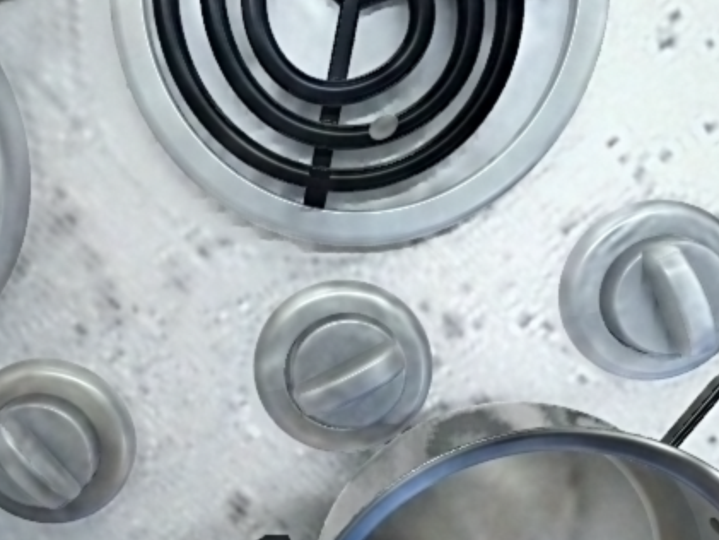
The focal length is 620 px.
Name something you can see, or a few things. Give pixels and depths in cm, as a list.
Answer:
- hob knob (675, 298): 17.5 cm

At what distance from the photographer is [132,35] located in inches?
6.22

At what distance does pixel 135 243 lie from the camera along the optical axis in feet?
0.593

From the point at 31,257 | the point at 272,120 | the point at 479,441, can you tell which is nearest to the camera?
the point at 479,441

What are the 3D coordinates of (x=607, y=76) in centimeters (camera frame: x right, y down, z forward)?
(6.9, -5.5, 18.2)

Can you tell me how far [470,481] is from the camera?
0.146m

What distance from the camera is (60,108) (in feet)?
0.562

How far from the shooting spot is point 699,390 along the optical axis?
204 mm

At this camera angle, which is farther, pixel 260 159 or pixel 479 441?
pixel 260 159

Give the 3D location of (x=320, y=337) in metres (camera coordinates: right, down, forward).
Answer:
(-0.012, 0.019, 0.179)

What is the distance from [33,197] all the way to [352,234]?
0.095 meters

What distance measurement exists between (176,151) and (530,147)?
0.096m

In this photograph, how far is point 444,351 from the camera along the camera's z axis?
0.195 metres

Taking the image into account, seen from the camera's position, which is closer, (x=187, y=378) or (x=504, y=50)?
(x=504, y=50)

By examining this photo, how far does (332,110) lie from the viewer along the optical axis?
0.546 feet

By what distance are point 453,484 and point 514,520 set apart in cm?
1.7

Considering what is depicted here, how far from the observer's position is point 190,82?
0.510ft

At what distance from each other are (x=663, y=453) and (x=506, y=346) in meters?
0.080
